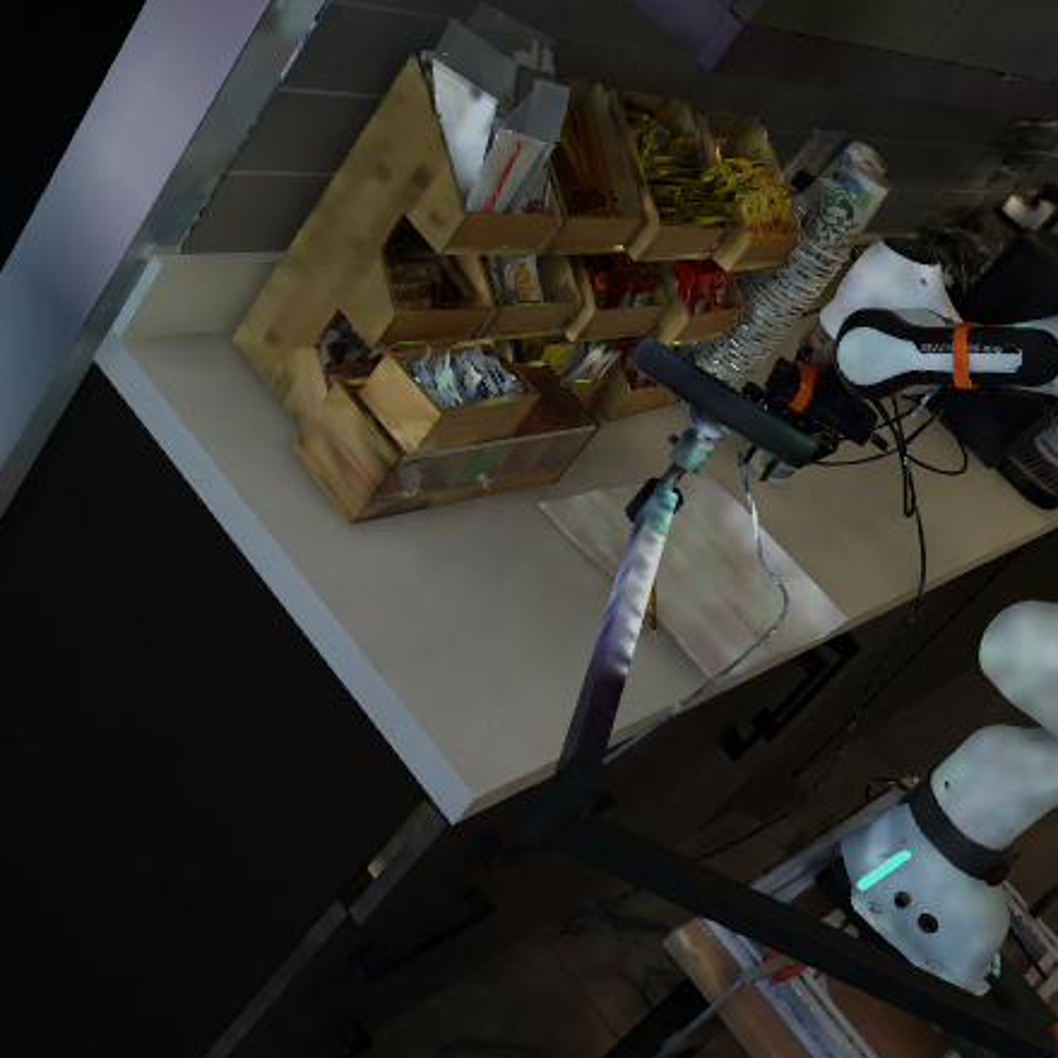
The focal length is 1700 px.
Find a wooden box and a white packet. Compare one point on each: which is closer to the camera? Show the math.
Wooden box: pixel (470, 470), depth ≈ 180.5 cm
White packet: pixel (501, 162), depth ≈ 164.0 cm
Depths: 164.0 < 180.5
Answer: white packet
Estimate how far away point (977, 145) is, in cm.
313.6
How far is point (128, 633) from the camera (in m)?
1.749
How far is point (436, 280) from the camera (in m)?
1.820
